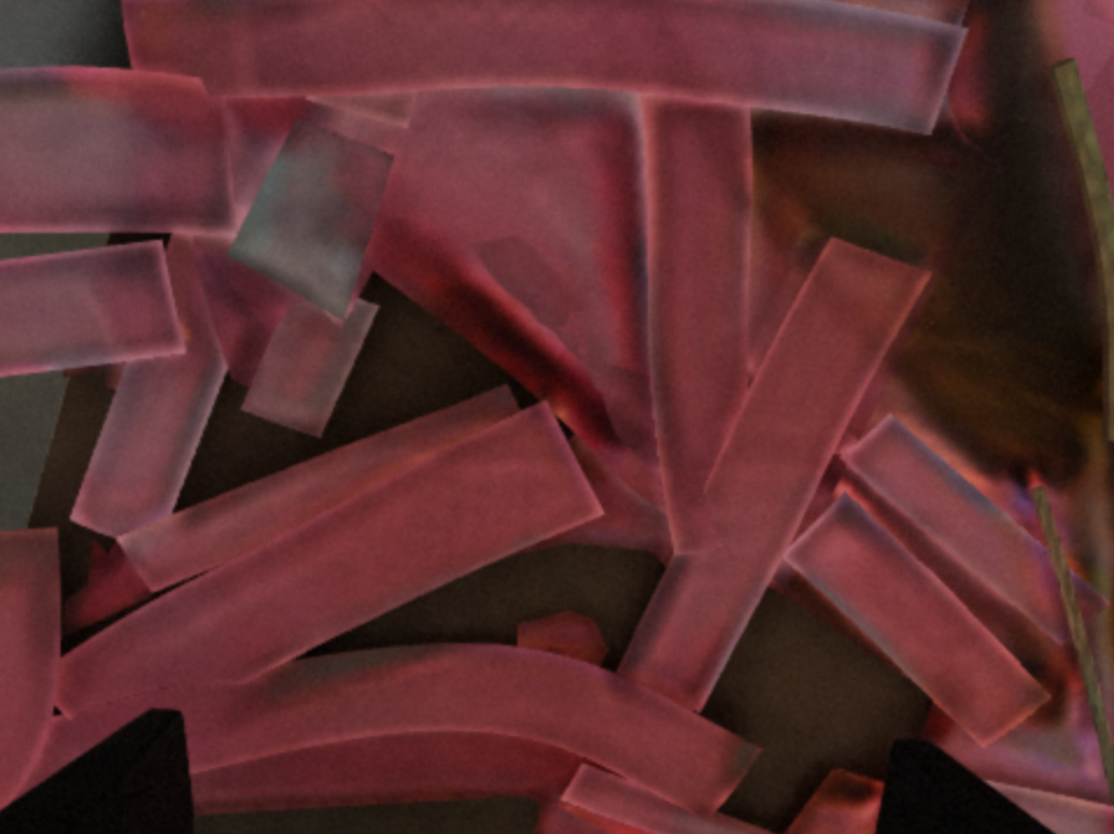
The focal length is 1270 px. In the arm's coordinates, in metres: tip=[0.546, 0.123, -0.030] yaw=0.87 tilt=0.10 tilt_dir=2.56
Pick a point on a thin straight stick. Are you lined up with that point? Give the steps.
Thin straight stick: pixel (1054, 543)
Spot straight below the gripper: (542, 485)
Offset right in the image: about 0.070 m
Offset up in the image: about -0.005 m
Image right, in the arm's axes = (cos(yaw), sin(yaw)) = (cos(0.87), sin(0.87)) = (0.645, 0.764)
Image up, in the arm's axes = (-sin(yaw), cos(yaw)) = (-0.764, 0.645)
Move = offset right * image right + offset up * image up = 0.070 * (0.645, 0.764) + (-0.005) * (-0.764, 0.645) = (0.049, 0.050) m
New position = tip + move = (0.546, 0.123) + (0.049, 0.050) = (0.595, 0.173) m
Length of the move = sqrt(0.049^2 + 0.050^2) = 0.070 m
Lined up (within 0.02 m)? 0.070 >= 0.02, so no
